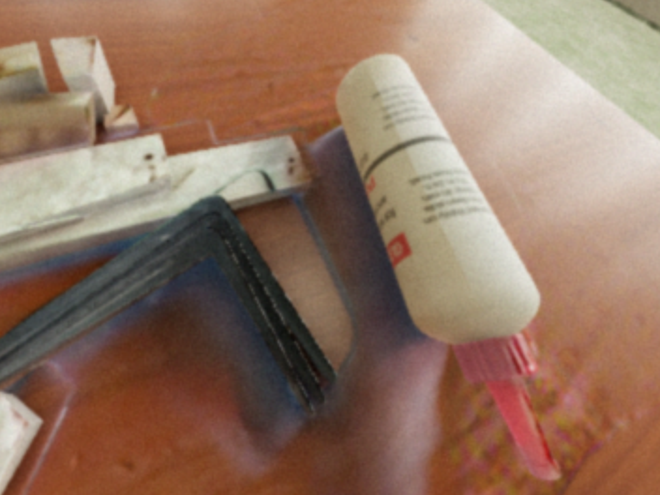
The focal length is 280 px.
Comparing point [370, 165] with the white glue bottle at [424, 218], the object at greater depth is point [370, 165].
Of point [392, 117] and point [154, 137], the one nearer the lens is point [154, 137].
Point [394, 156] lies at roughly 170 mm from the camera.
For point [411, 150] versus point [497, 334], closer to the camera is point [497, 334].
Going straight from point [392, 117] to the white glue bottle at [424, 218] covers 70 mm.
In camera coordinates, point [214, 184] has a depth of 163 mm.
